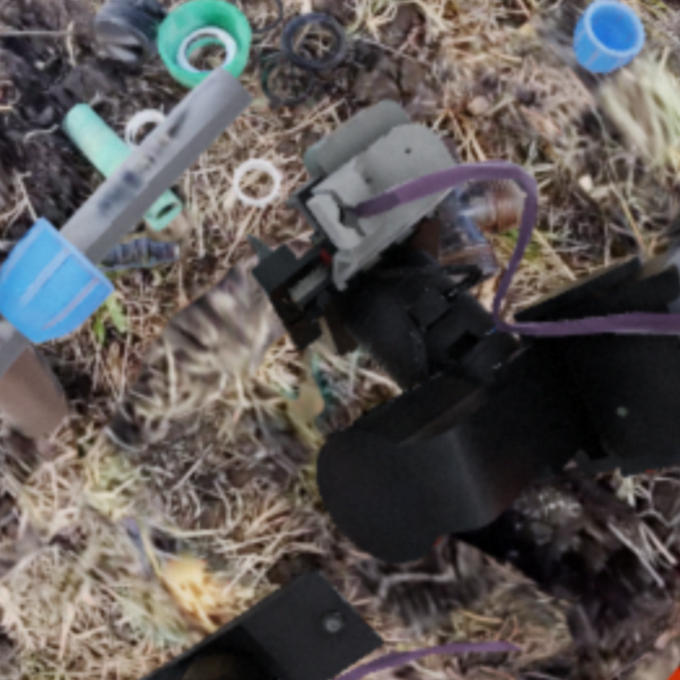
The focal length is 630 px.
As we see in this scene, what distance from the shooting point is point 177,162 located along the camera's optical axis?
0.959 ft

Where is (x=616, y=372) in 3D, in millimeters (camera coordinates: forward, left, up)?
(226, -104, -16)

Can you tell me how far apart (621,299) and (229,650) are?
33.1 centimetres

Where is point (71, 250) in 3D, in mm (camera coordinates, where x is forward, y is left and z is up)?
(282, 128, 38)

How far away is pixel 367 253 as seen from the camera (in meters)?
0.238

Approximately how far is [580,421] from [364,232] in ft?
0.425

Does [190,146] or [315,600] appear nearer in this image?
[190,146]

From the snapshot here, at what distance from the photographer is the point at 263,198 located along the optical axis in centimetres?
44.0

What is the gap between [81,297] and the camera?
29.2cm

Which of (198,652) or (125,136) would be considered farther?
(125,136)

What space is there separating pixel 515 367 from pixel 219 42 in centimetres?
36.2

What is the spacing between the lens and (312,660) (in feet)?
1.314

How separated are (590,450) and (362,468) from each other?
0.338ft

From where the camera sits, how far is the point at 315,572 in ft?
1.325

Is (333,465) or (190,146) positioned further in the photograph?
(190,146)

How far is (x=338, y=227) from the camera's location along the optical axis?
0.675 ft

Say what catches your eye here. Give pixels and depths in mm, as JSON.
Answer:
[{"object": "blue compression nut", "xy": [58, 289], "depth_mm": 284}]

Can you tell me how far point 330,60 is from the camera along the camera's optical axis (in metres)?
0.449
